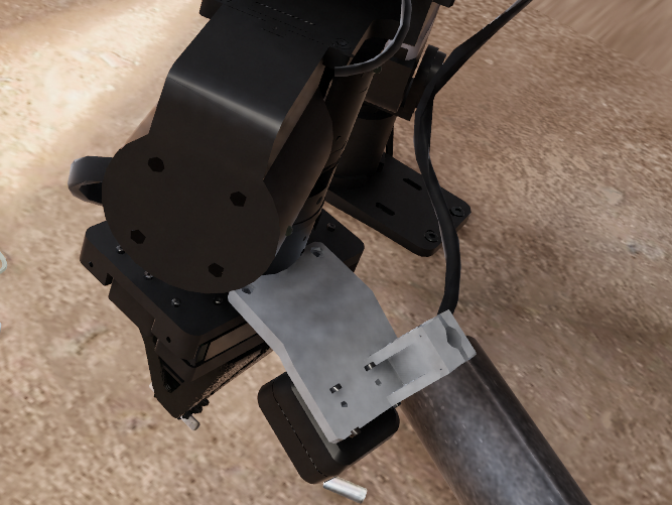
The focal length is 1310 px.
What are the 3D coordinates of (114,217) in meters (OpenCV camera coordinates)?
(-0.067, -0.011, 0.393)

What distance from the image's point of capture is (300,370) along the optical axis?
1.527 feet

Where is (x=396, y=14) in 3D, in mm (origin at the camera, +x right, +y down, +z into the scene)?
(20, -77, 424)

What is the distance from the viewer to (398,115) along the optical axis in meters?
0.865

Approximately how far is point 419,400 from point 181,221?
1.148 ft

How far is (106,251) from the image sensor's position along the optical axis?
0.486 meters

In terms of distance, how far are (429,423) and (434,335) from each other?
9.35 inches

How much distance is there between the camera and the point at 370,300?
500 mm

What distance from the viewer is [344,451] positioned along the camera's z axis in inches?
18.57

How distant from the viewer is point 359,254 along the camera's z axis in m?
0.532

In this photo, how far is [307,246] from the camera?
51.0 centimetres

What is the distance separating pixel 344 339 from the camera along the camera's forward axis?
1.587 ft

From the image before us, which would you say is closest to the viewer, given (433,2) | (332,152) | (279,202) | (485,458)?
(279,202)

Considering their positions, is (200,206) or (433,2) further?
(433,2)

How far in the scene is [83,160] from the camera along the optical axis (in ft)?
1.315

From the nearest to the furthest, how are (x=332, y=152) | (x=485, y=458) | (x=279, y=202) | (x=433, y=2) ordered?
(x=279, y=202) → (x=433, y=2) → (x=332, y=152) → (x=485, y=458)

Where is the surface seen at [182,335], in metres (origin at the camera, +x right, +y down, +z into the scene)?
(-0.055, 0.030, 0.469)

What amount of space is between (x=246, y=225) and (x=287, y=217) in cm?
1.3

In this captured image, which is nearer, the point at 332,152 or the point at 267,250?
the point at 267,250

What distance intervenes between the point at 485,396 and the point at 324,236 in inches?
8.07

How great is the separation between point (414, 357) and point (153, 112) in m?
0.149

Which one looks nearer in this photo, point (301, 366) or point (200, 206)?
point (200, 206)

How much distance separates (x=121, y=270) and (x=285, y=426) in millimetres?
83
